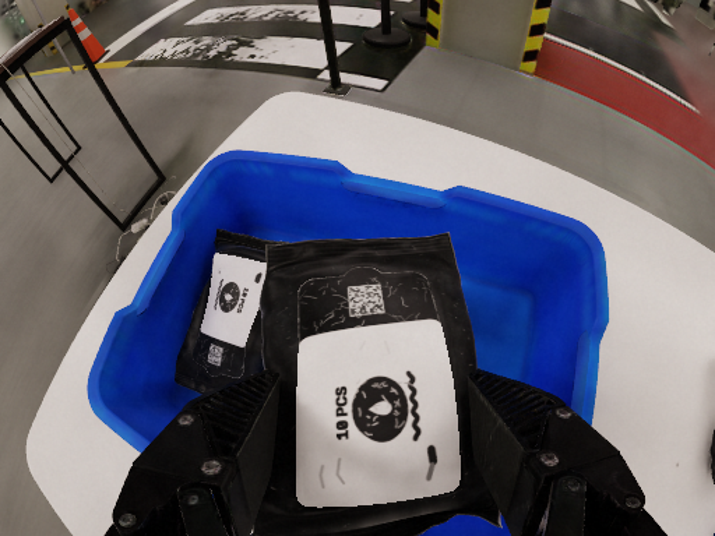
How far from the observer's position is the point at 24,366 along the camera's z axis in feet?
3.39

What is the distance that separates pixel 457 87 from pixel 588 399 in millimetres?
1878

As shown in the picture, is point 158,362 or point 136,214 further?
point 136,214

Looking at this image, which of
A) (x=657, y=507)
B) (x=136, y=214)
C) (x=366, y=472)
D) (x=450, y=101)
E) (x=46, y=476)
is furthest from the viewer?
(x=450, y=101)

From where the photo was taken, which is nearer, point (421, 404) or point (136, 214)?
point (421, 404)

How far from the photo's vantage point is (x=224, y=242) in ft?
0.90

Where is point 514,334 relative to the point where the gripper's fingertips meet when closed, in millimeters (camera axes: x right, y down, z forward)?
(120, 3, 115)

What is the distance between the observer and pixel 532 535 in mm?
58

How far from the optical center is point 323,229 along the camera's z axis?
29.3 cm

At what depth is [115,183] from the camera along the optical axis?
4.953ft

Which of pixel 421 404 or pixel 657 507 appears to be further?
pixel 657 507

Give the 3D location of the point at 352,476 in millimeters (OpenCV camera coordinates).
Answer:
(-2, 64, 91)

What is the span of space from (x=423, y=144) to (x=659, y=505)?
443 mm

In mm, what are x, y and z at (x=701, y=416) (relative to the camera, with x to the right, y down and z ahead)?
(336, 145, 187)

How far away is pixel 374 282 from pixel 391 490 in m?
0.08

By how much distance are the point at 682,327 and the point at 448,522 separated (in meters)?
0.30

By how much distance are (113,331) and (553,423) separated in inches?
9.94

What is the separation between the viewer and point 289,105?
418 mm

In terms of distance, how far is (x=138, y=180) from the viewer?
1.49m

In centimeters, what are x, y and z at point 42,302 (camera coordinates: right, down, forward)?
(-158.2, 17.2, 119.3)

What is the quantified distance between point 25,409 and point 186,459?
1.82 metres

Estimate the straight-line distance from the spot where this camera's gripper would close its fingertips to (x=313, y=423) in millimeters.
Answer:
38

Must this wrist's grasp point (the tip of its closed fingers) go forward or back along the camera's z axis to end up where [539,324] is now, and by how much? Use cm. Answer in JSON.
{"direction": "forward", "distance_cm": 10.4}

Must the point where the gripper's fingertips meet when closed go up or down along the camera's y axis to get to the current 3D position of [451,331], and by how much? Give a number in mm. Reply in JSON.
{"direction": "up", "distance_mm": 26}

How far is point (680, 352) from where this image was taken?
8.73 inches

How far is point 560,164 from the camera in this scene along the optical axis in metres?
1.34

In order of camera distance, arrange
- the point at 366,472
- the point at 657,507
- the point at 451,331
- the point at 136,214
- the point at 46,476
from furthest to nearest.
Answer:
the point at 136,214
the point at 46,476
the point at 657,507
the point at 451,331
the point at 366,472
